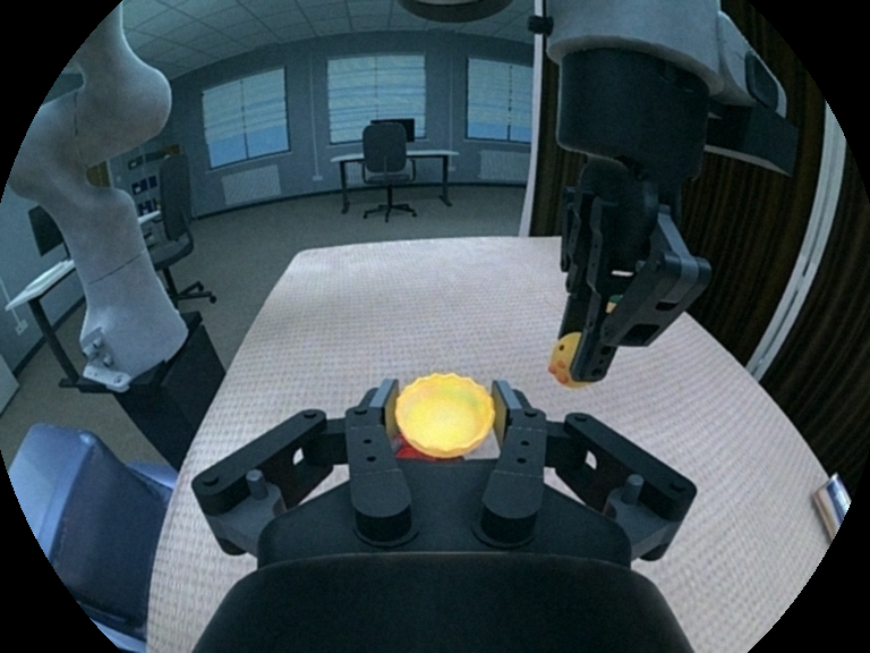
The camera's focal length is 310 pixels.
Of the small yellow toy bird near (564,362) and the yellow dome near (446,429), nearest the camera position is the yellow dome.
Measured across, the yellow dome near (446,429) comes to 1.8 inches.
